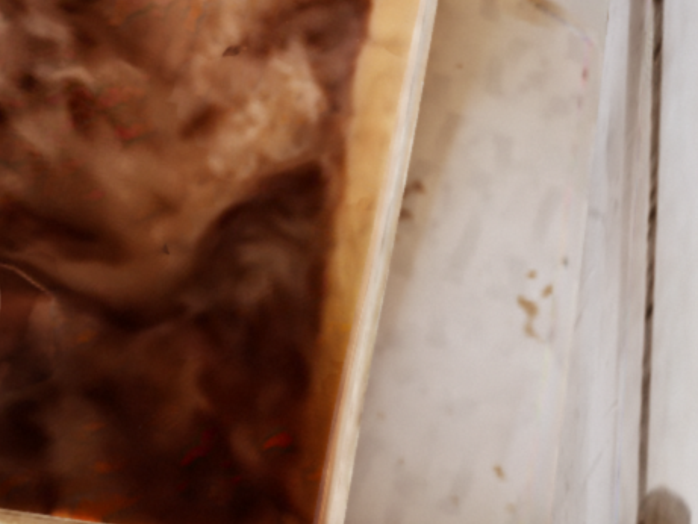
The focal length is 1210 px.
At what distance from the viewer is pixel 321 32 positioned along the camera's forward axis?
17.30 inches

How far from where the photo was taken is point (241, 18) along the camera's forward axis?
0.441 metres

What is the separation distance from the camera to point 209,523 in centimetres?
39.1

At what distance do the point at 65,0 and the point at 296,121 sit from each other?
9.1 cm

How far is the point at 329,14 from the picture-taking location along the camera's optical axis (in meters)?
0.439

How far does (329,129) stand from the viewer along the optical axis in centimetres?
43.0

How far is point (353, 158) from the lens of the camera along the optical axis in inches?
16.69

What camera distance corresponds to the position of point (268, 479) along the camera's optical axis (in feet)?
1.299

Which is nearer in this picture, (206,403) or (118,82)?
(206,403)

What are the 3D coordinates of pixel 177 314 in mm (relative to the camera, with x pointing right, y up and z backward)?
(-58, -18, -409)

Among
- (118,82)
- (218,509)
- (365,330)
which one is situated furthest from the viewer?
(118,82)

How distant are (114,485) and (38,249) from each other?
84 mm

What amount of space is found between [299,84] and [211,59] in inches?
1.31

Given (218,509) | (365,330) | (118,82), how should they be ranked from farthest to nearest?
(118,82) > (218,509) > (365,330)

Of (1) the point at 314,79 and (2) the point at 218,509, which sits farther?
(1) the point at 314,79

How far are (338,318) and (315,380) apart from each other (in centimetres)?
2.2

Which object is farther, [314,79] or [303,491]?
[314,79]

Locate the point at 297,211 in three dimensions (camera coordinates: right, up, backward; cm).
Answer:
(-1.8, 1.7, -41.3)

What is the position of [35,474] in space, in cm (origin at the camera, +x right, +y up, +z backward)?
(-9.5, -6.5, -36.6)

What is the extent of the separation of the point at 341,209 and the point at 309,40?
7.0cm

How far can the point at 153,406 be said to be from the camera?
0.393m

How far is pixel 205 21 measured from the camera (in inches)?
17.29
